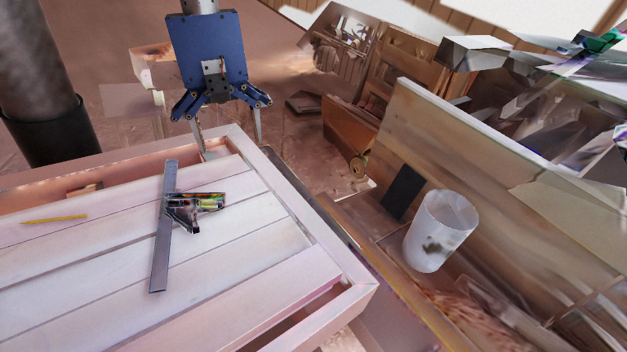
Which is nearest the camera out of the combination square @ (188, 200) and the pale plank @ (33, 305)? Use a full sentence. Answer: In the comparison between the combination square @ (188, 200) and the pale plank @ (33, 305), the closer to the camera is the pale plank.
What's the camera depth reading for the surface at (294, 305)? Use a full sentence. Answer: The surface at (294, 305) lies at roughly 0.451 metres from the camera.
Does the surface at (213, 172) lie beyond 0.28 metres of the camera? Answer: Yes.
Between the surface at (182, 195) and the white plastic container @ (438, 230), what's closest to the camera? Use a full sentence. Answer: Of the surface at (182, 195) and the white plastic container @ (438, 230), the lower depth value goes to the surface at (182, 195).
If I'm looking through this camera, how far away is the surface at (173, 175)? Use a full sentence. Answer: From where the picture was taken, the surface at (173, 175) is about 0.612 metres away.
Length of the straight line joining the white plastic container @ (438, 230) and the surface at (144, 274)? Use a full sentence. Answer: The white plastic container @ (438, 230) and the surface at (144, 274) sit about 0.578 metres from each other.
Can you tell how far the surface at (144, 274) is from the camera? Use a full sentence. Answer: The surface at (144, 274) sits 0.465 metres from the camera.
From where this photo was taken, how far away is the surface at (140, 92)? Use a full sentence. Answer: The photo places the surface at (140, 92) at a depth of 1.828 metres.
